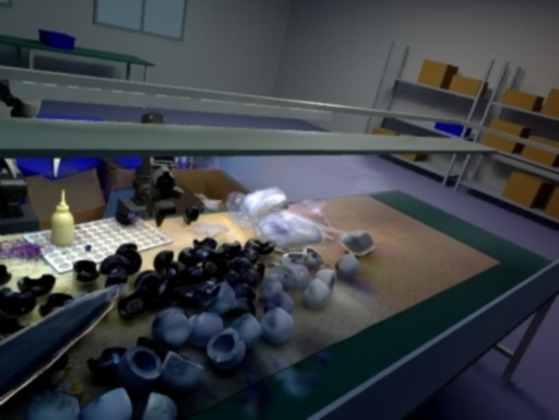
How far would I have to move to get from the spot at <64, 400> to the black curved housing located at <104, 368> in a straight line? Round it. Write numbers in words.
twelve centimetres
How far is the black curved housing located at <104, 368> from where the picture was taken? Round it. Write numbers in words.
eighty-two centimetres
How far off is the spot at <64, 400> from whoever took this picture? Round it. Write numbers in words.
seventy centimetres
the depth at the spot at <465, 247>? Round it. Write numbers in words.
two hundred three centimetres
How far would I have to move to get from the spot at <167, 376> to the spot at <358, 298> in a straight line? Round it. Write numbers in words.
seventy-four centimetres
Determine the distance from the spot at <201, 172> to the spot at <23, 245>. Round it. Write numbers in words.
one hundred eighty-seven centimetres
Which of these is closer to the viewer: the spot at <201, 172> or the spot at <167, 376>?
the spot at <167, 376>
